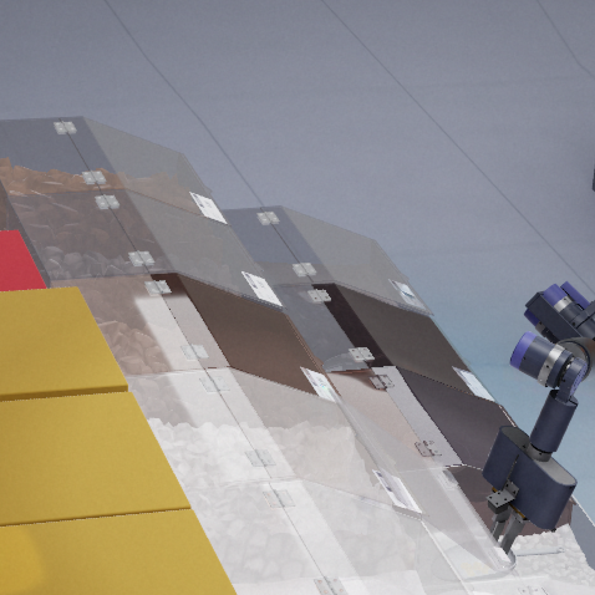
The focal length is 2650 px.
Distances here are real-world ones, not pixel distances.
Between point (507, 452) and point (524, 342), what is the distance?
18.6 cm

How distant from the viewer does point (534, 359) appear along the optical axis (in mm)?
3922

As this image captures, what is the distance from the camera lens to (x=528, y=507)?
397.8 cm

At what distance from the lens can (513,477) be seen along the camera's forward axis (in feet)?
13.13

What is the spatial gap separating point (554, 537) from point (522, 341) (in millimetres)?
413

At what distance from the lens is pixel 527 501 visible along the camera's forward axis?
398.0cm

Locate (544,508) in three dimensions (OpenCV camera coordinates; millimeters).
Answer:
(370, 316, 3955)

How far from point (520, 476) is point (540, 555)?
0.22 metres

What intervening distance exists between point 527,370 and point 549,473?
160 mm

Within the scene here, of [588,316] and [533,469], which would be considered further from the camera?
[588,316]

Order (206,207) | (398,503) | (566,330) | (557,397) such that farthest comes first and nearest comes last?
(206,207)
(566,330)
(557,397)
(398,503)

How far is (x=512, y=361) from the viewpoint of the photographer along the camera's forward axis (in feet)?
12.93

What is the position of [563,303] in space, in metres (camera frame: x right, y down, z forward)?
(0.428, 0.009, 4.260)

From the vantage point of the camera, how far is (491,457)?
403.7 centimetres

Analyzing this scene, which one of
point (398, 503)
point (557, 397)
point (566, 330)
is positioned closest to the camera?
point (398, 503)

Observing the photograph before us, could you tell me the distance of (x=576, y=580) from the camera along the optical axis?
409.1cm

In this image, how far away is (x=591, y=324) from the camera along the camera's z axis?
4257 mm

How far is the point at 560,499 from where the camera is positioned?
12.949ft

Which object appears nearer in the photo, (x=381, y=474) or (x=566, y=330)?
(x=381, y=474)

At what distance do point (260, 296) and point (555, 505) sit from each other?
63.9 cm

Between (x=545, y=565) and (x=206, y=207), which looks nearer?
(x=545, y=565)

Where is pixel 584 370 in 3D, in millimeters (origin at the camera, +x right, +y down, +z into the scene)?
(428, 109, 3944)

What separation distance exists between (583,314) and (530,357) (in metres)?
0.36
